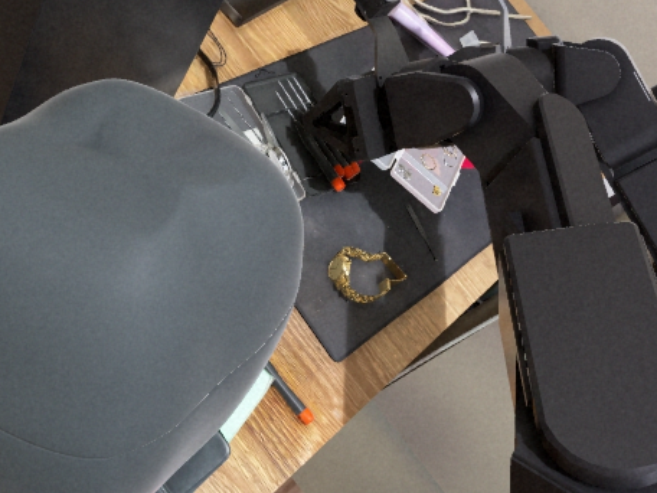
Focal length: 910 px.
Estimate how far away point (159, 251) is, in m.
0.415
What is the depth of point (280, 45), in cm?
90.6
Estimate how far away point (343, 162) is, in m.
0.854
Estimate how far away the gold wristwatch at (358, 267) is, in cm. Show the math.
True size ≈ 5.4 cm
Opposite edges: (342, 249), (383, 295)
Size in the image = sqrt((383 - 342)^2 + (295 - 249)^2) = 62 px
Distance = focal length * true size / size in the image = 910 * 5.4 / 62 = 79.3 cm
